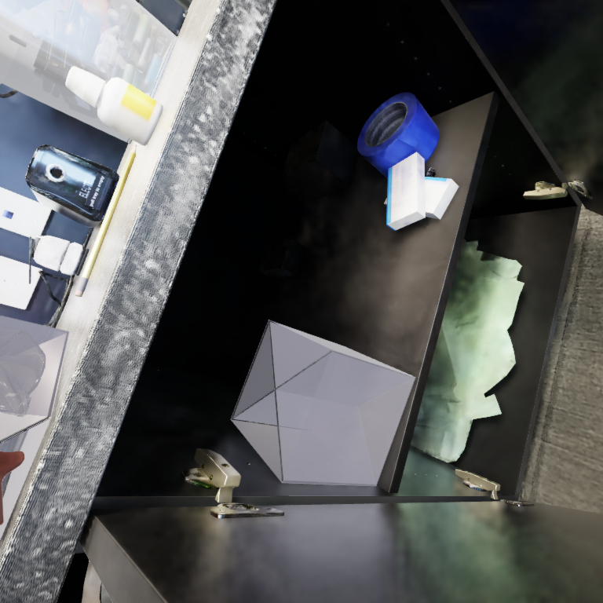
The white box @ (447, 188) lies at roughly 49.2 cm from the camera.
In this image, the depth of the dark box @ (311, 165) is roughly 67.6 cm.
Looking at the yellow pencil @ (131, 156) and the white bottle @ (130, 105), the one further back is the yellow pencil.
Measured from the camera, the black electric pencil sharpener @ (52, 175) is 47.7 cm away.
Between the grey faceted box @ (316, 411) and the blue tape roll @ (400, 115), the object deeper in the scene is the blue tape roll.
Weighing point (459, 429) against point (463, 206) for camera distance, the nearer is point (463, 206).
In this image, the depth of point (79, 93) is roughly 27.7 cm.
